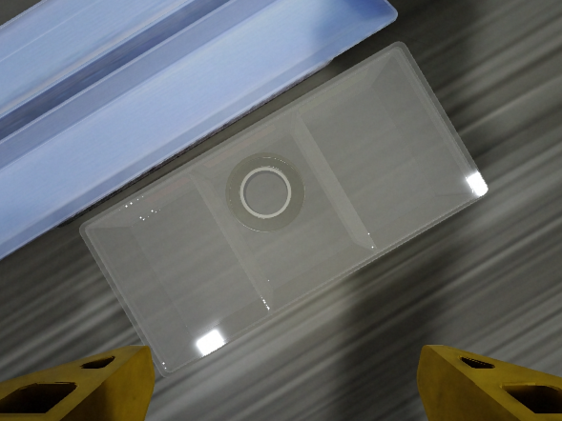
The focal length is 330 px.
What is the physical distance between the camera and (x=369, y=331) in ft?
0.784

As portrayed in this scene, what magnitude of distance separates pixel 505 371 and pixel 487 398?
1.2 cm

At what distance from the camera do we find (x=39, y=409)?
0.218 ft

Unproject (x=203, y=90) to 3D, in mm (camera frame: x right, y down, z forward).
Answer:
(-43, -67, 183)

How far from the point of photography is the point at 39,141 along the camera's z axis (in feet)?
0.588

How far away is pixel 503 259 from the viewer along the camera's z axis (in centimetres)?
24.0

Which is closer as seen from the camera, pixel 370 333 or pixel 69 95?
pixel 69 95

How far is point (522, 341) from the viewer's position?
24.0 cm

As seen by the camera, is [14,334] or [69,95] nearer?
[69,95]

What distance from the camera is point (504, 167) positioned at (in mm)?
241

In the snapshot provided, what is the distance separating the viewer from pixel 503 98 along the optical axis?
242mm

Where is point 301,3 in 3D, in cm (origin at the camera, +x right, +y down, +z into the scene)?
(1.1, -11.5, 18.4)

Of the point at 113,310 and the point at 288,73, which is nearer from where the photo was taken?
the point at 288,73

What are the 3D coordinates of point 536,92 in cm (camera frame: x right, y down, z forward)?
(18.4, -8.5, 24.2)

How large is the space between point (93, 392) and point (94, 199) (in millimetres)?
134

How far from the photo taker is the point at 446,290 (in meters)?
0.240

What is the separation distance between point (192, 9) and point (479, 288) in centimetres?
25.7

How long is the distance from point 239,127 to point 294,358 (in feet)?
0.567

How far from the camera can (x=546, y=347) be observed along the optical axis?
0.786 feet

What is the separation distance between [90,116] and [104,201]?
0.074 metres

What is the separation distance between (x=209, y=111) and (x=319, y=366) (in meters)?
0.189
